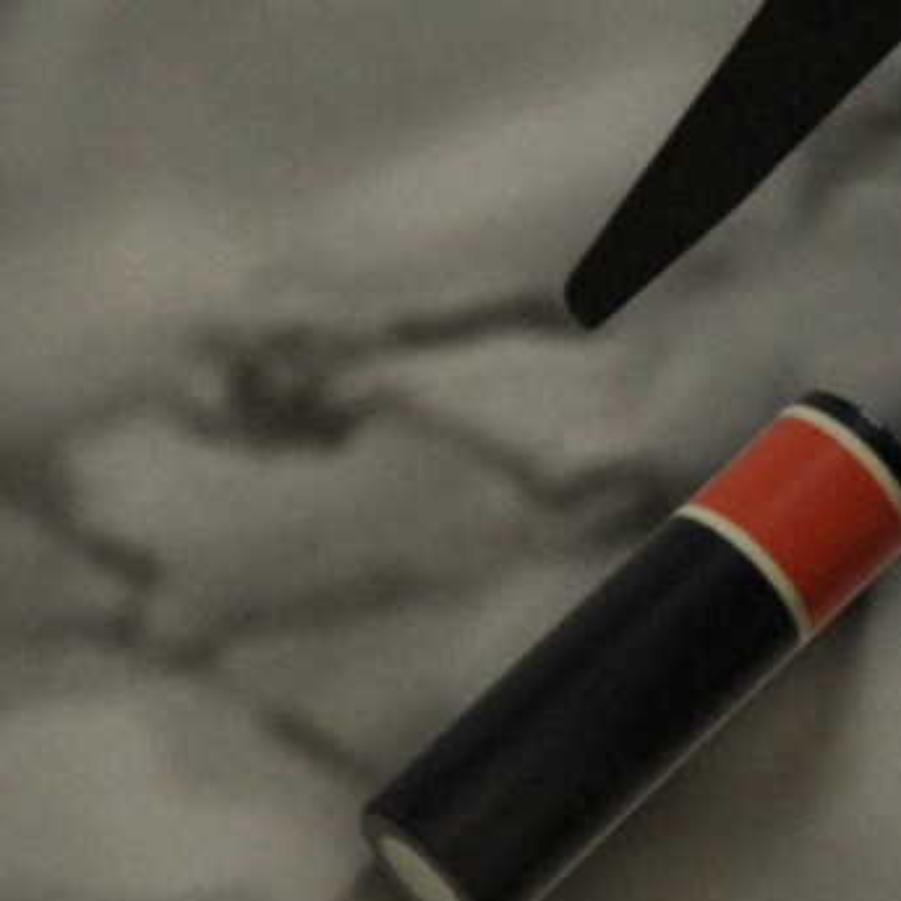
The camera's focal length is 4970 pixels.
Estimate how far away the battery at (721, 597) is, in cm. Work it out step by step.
Actual span ~ 5.0 cm
Endpoints: (405, 895), (893, 436)
Span in the image = sqrt((893 - 405)**2 + (895 - 436)**2) = 670 px
Depth = focal length * actual span / span in the image = 4970 * 5.0 / 670 = 37.1 cm
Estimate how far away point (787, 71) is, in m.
0.310
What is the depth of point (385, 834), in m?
0.365
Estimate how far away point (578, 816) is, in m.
0.364
